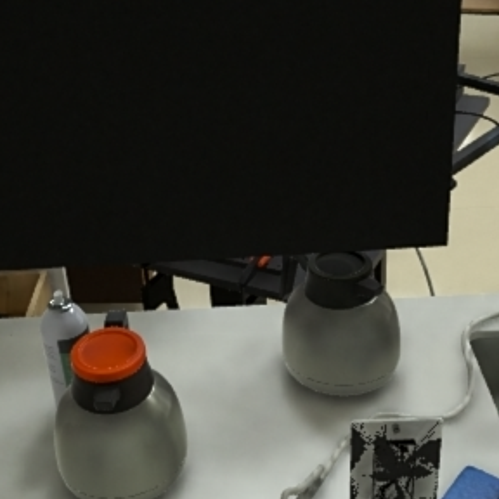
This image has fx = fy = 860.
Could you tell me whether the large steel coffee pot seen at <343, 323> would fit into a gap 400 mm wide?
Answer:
Yes.
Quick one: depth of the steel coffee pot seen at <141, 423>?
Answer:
1020 mm, roughly.
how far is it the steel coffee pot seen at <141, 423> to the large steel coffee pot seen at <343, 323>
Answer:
Somewhere around 314 mm.
